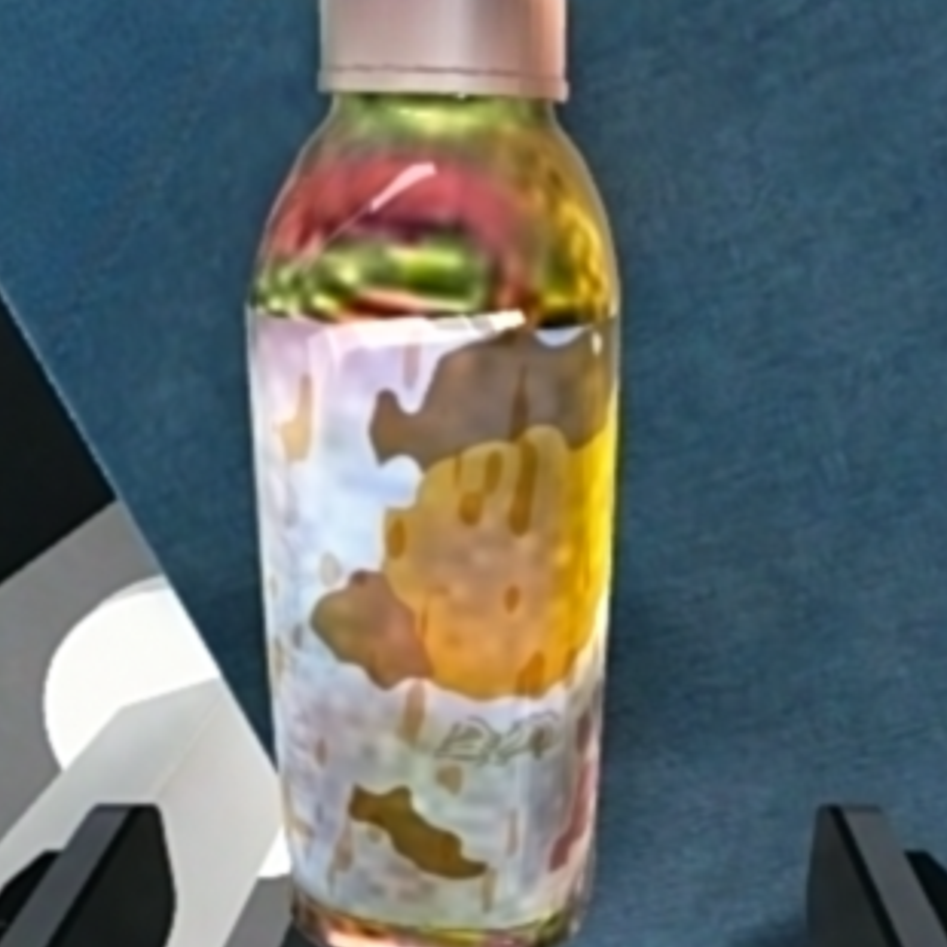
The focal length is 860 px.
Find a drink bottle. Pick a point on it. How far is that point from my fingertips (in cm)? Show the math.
Where the fingertips would meet: pixel (491, 822), depth ≈ 12.0 cm
Drink bottle: pixel (413, 853), depth ≈ 15.0 cm
Forward = object depth - fingertip depth = 15.0 - 12.0 = 3.0 cm
Right of the fingertips ≈ -1.5 cm
Down from the fingertips ≈ 1.9 cm
Distance = √(forward² + right² + down²) = √(3.0² + (-1.5)² + 1.9²) = 3.9 cm
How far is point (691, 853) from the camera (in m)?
0.222
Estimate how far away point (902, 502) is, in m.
0.184
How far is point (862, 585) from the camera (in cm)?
19.1
